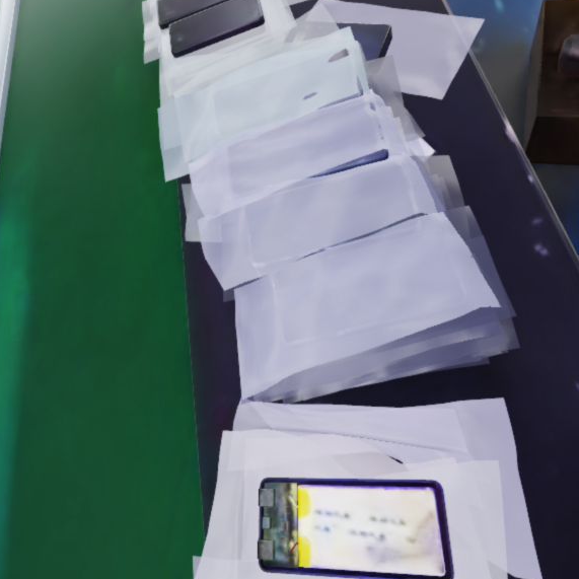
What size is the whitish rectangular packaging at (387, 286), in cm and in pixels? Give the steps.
Real size ~ 18.1 cm
Edges: (237, 341), (470, 257)
Size in the image = sqrt((470 - 237)**2 + (341 - 257)**2) = 248 px
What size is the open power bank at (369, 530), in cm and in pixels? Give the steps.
Real size ~ 14.0 cm
Edges: (258, 528), (449, 532)
Size in the image = sqrt((449 - 258)**2 + (532 - 528)**2) = 191 px
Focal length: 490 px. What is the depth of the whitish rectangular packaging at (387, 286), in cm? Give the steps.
Distance from the camera = focal length * real size / size in the image = 490 * 18.1 / 248 = 35.8 cm
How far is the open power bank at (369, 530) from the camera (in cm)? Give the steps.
Distance from the camera = focal length * real size / size in the image = 490 * 14.0 / 191 = 35.9 cm
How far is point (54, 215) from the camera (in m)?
0.701
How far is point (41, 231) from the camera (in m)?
0.696
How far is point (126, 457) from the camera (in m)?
0.520
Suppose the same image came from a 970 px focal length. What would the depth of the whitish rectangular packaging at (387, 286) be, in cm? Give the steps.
Distance from the camera = focal length * real size / size in the image = 970 * 18.1 / 248 = 70.8 cm
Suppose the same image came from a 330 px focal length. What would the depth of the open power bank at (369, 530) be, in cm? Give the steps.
Distance from the camera = focal length * real size / size in the image = 330 * 14.0 / 191 = 24.2 cm
